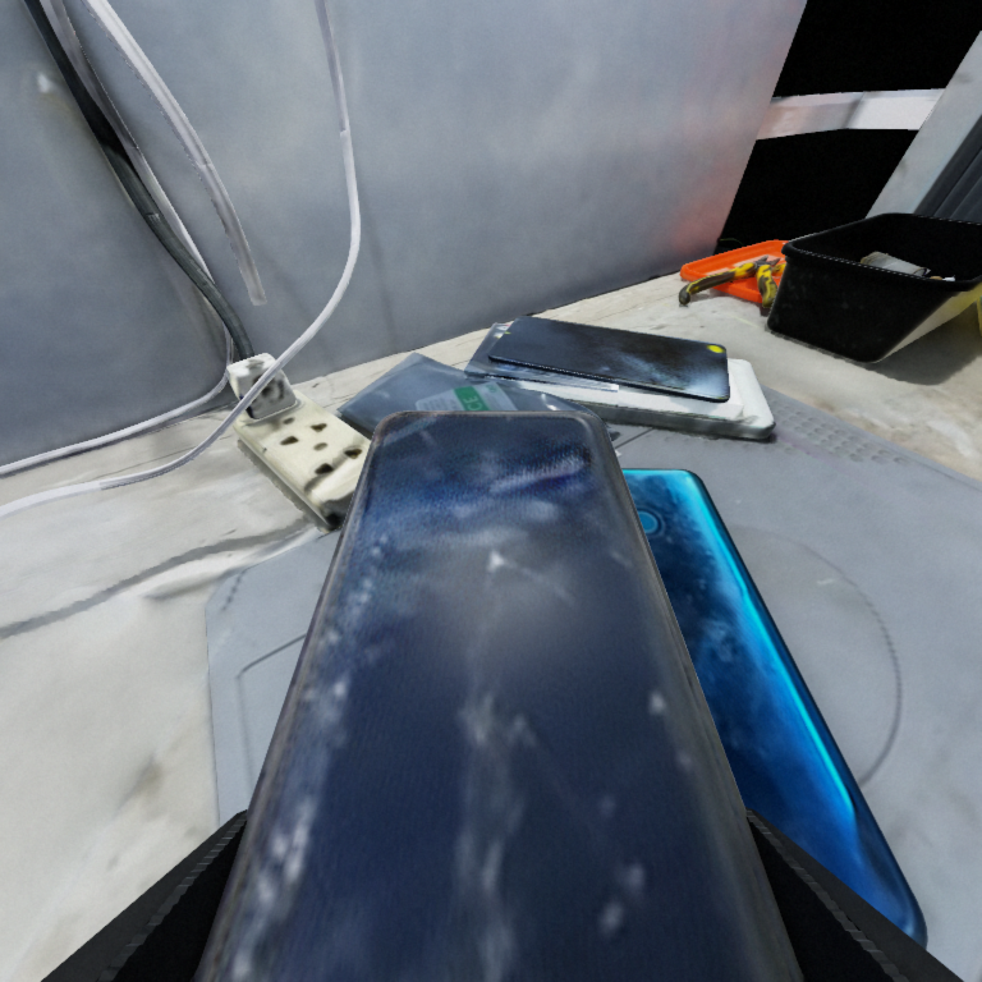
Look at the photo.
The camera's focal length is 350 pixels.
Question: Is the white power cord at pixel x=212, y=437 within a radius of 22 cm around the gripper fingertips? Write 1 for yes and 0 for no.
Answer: 1

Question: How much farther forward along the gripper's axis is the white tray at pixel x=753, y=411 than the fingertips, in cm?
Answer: 15.0 cm from the fingertips.

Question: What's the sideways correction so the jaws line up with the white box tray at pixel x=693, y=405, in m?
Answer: It's 0.121 m right.

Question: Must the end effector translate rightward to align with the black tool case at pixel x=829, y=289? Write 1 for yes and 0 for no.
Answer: 1

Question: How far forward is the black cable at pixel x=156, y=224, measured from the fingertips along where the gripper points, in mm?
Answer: 128 mm along the approach axis.

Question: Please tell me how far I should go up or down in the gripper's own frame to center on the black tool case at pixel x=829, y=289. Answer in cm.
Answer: Move 19.7 cm up.

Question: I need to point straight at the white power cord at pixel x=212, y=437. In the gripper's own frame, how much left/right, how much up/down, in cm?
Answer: It's 11.7 cm left and 7.6 cm up.

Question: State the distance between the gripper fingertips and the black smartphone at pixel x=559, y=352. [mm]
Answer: About 234 mm.

